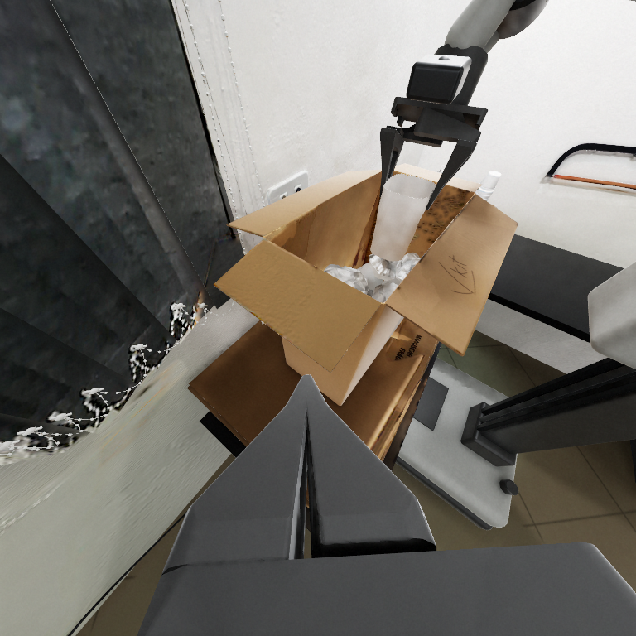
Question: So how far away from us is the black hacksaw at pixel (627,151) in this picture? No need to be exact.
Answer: about 65 centimeters

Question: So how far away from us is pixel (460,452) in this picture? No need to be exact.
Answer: about 77 centimeters

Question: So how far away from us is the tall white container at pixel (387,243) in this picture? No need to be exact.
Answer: about 35 centimeters

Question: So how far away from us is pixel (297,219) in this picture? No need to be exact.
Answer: about 27 centimeters

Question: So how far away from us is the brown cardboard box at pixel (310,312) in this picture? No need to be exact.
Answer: about 19 centimeters

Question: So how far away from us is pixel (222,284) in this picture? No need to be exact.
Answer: about 22 centimeters

